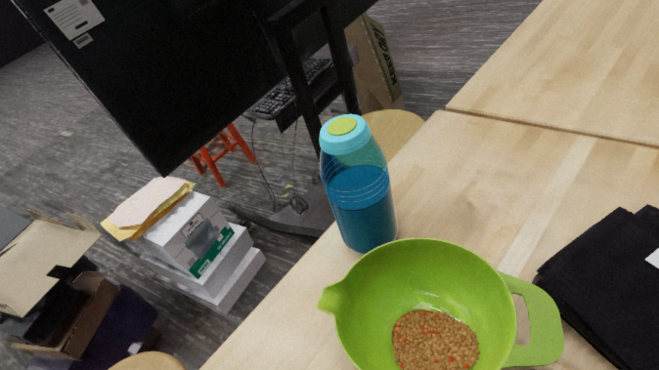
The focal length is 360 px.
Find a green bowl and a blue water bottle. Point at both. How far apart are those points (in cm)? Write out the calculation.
Green bowl: at (402, 320), depth ≈ 45.9 cm
Blue water bottle: at (363, 213), depth ≈ 47.8 cm
Difference in the image plane ≈ 14.7 cm
Depth difference = 47.8 − 45.9 = 1.9 cm
Distance = √(difference in the image plane² + depth difference²) = √(14.7² + 1.9²) = 14.8 cm
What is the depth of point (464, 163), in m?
0.63
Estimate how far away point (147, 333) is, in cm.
152.7
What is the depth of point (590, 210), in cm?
50.3
